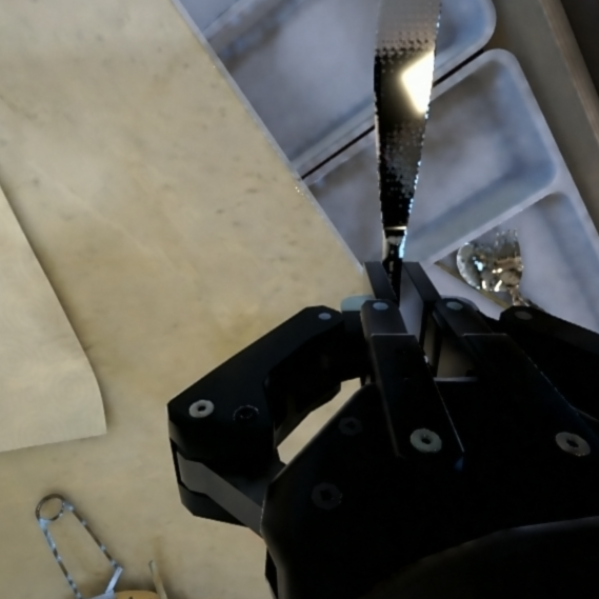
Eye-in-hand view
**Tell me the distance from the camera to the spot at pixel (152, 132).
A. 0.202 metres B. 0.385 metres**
A

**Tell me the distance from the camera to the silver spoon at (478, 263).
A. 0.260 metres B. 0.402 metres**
B

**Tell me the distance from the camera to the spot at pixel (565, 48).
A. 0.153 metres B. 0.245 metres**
B

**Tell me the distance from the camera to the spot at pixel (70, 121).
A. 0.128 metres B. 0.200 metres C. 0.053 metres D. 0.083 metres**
B

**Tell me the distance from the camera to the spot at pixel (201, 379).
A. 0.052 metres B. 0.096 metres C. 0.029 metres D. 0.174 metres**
B

